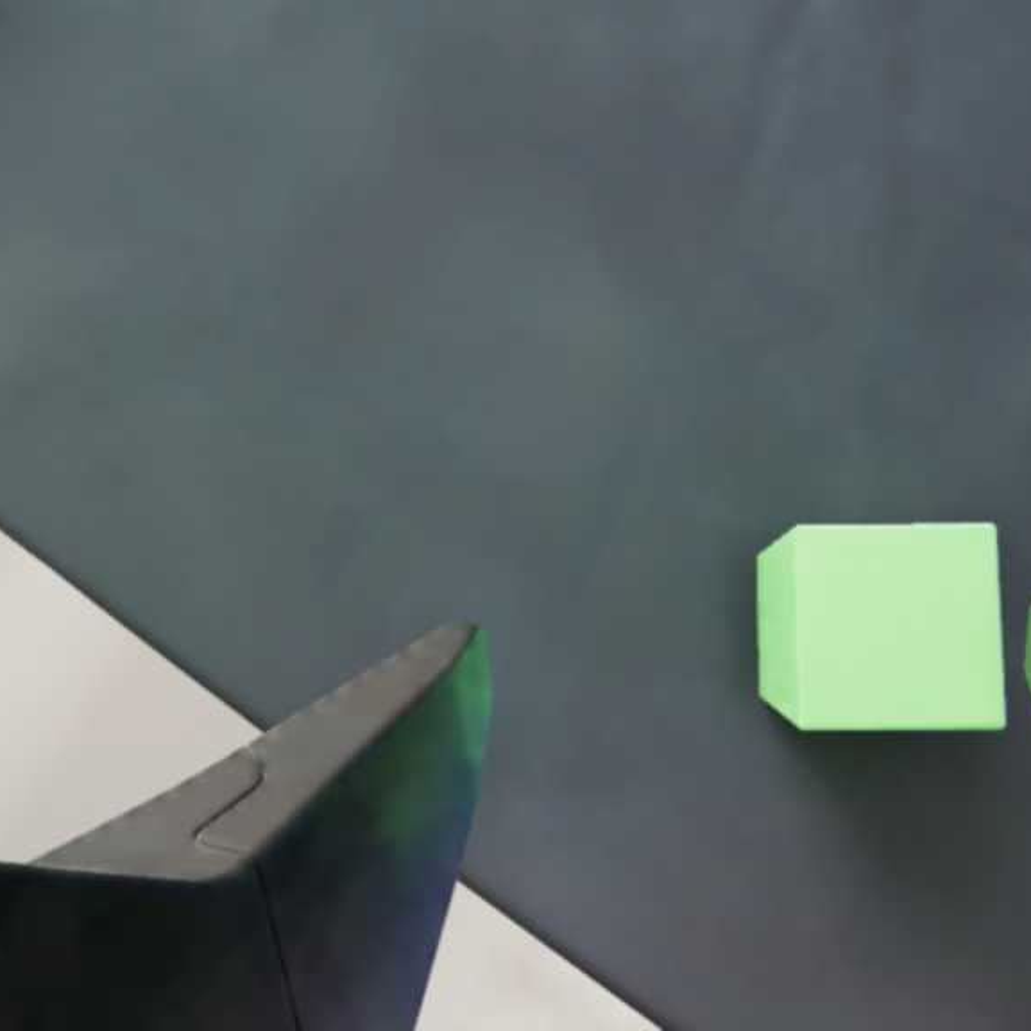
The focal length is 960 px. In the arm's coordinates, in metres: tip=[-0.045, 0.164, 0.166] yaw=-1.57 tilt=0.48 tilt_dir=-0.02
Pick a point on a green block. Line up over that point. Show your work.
Green block: at (931, 657)
Going straight down, the gripper lands at: (720, 641)
Offset right in the image ≈ 0.026 m
Offset up in the image ≈ -0.003 m
Image right, in the arm's axes = (cos(yaw), sin(yaw)) = (cos(-1.57), sin(-1.57)) = (0.001, -1.000)
Image up, in the arm's axes = (-sin(yaw), cos(yaw)) = (1.000, 0.001)
Move = offset right × image right + offset up × image up = 0.026 × (0.001, -1.000) + (-0.003) × (1.000, 0.001) = (-0.003, -0.026) m
New position = tip + move = (-0.045, 0.164) + (-0.003, -0.026) = (-0.048, 0.138) m
Length of the move = √((-0.003)² + (-0.026)²) = 0.026 m
Lined up to begin with (within 0.02 m)? 0.026 ≥ 0.02, so no
